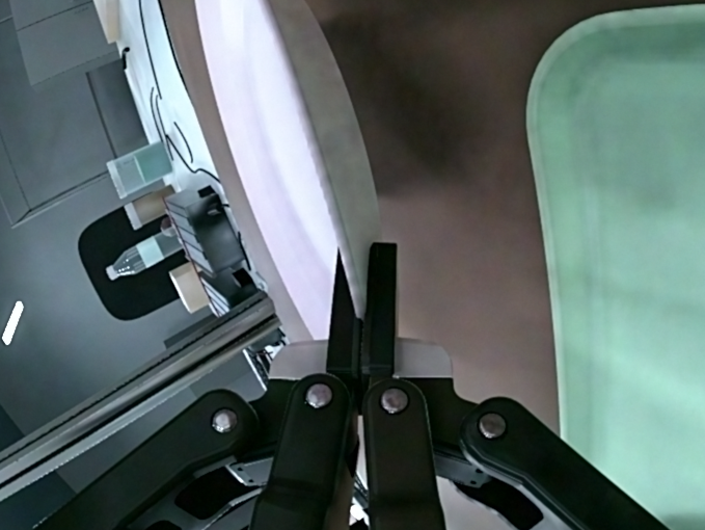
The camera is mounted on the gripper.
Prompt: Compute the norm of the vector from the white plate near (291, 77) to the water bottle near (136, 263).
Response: Around 1018 millimetres, point to point.

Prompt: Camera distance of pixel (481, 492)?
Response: It's 87 millimetres away.

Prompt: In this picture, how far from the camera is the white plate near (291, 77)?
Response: That's 75 millimetres.

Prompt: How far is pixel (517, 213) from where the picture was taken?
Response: Somewhere near 161 millimetres.

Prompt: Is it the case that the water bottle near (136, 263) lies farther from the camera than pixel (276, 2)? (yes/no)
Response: Yes.

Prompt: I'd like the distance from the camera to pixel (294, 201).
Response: Pixel (294, 201) sits about 219 millimetres away.

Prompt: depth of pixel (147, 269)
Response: Close to 1788 millimetres.

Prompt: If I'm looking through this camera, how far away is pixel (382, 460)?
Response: 72 millimetres.

